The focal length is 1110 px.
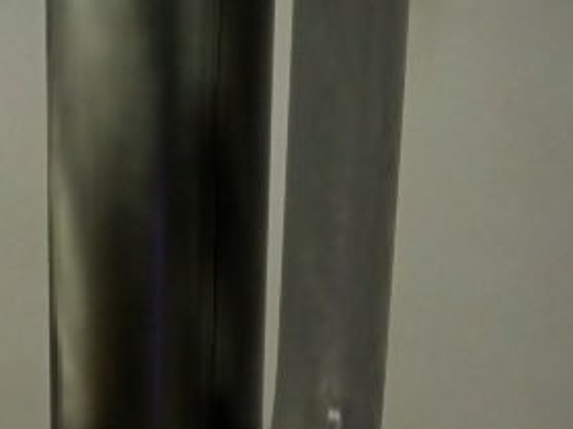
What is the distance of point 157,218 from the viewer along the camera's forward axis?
3.40 inches

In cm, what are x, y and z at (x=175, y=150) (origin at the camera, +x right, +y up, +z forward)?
(-0.9, 0.5, 8.5)

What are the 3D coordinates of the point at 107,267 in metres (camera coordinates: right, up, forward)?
(-0.014, -0.004, 0.088)

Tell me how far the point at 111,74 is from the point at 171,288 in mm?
18

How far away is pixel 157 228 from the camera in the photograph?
87 millimetres

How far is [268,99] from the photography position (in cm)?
9.1

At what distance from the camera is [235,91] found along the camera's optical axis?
0.087 m

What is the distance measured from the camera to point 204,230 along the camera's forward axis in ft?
0.288

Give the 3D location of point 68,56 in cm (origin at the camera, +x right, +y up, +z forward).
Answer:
(-1.7, 1.3, 8.6)

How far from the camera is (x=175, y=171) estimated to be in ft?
0.282

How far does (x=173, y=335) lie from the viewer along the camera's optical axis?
0.089m

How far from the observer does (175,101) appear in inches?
3.33

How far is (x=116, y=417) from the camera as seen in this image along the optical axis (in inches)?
3.56
